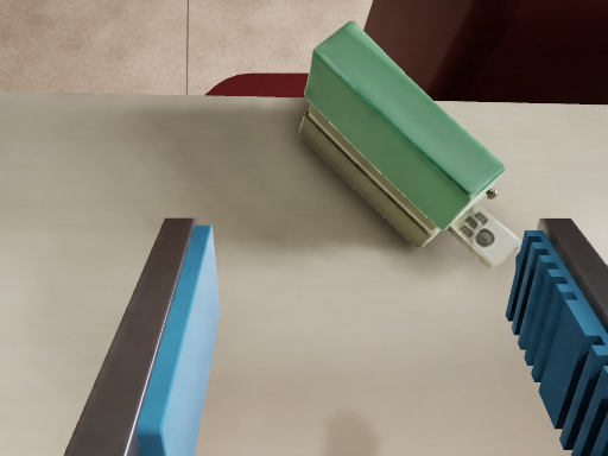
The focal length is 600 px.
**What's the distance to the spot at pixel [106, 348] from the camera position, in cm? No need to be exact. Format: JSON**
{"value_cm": 18}

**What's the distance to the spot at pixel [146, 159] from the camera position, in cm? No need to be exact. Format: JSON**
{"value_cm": 21}

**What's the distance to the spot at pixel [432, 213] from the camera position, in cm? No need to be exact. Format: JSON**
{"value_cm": 19}

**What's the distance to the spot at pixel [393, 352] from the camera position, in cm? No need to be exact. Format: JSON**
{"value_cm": 20}

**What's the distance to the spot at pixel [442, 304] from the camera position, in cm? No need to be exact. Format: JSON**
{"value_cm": 21}

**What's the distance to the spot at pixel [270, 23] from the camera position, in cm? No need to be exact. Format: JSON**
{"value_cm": 123}

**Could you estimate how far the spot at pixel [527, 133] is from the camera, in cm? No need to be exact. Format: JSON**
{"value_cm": 24}

